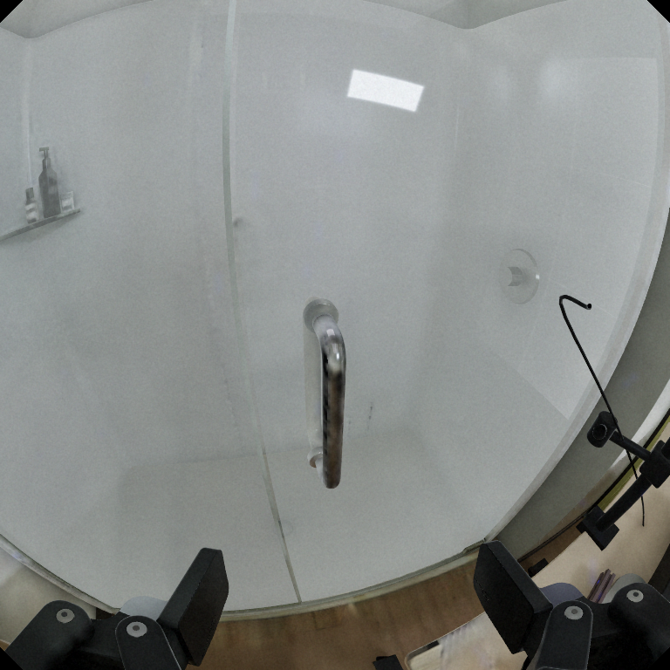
sensor-to-spot at pixel (419,643) distance:
69.8cm
sensor-to-spot at pixel (329,621) distance:
79.1cm
sensor-to-spot at pixel (220,605) distance:
7.0cm
sensor-to-spot at pixel (209,569) distance:
7.0cm
sensor-to-spot at pixel (334,620) distance:
79.4cm
sensor-to-spot at pixel (413,586) distance:
90.7cm
camera depth of the spot at pixel (283,611):
81.3cm
